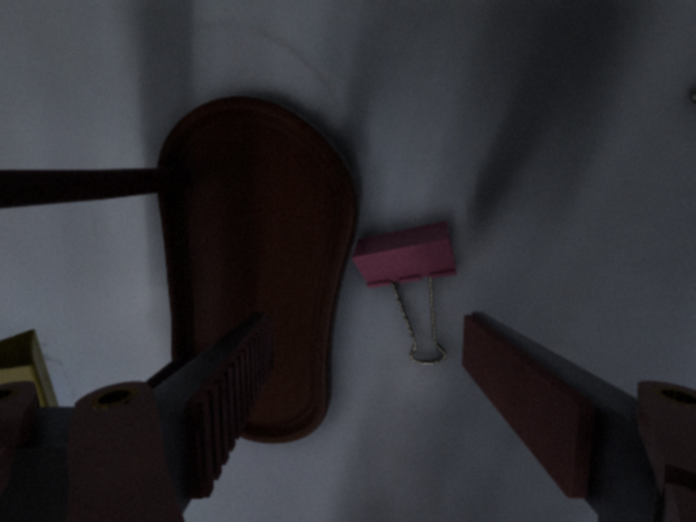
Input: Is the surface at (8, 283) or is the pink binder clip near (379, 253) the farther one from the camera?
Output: The surface at (8, 283)
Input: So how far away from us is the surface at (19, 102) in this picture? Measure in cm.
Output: About 23.3 cm
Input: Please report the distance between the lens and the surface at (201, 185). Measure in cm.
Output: About 20.2 cm
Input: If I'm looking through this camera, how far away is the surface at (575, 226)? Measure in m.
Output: About 0.154 m
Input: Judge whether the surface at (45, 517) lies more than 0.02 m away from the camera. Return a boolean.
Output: True
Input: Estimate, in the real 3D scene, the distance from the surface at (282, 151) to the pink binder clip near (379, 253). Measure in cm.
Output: About 8.1 cm
